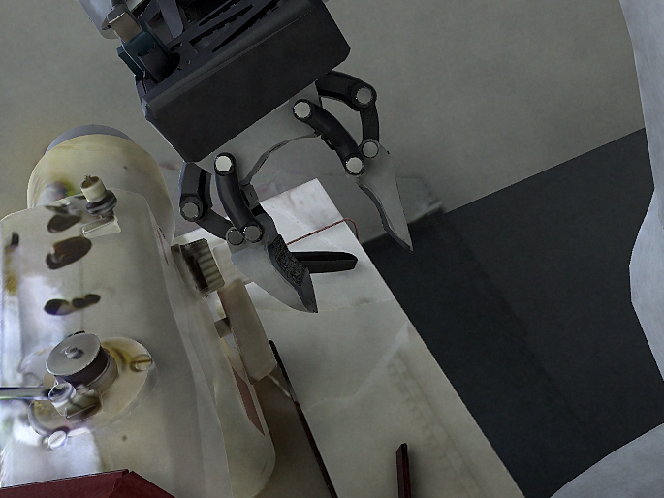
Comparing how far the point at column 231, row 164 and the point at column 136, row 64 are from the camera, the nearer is the point at column 136, row 64.
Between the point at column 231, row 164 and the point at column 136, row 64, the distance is 9 cm.
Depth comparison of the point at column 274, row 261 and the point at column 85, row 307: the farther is the point at column 85, row 307.
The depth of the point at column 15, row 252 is 49 cm.
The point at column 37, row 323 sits 43 cm from the camera.
